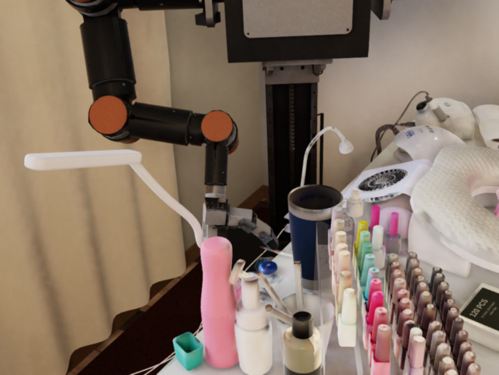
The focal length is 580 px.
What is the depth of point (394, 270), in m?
0.849
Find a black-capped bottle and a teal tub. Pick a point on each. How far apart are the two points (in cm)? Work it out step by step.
Black-capped bottle: pixel (298, 360), depth ≈ 71.3 cm
Teal tub: pixel (186, 350), depth ≈ 89.7 cm
Offset in the image plane ≈ 16.3 cm
Depth offset = 89.7 - 71.3 = 18.4 cm
Distance = sqrt(offset in the image plane^2 + depth offset^2) = sqrt(16.3^2 + 18.4^2) = 24.6 cm
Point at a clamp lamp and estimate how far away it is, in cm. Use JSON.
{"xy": [92, 160], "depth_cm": 64.9}
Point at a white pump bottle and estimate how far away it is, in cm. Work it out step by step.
Position in the image: (255, 316)
Edge pixels: (235, 318), (267, 315)
Span in pixels = sqrt((267 - 235)^2 + (318 - 315)^2) = 32 px
Real span ≈ 4.5 cm
Distance = focal length * real span / span in pixels = 580 * 4.5 / 32 = 81.6 cm
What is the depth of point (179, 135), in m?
1.219
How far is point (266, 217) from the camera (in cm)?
272.6
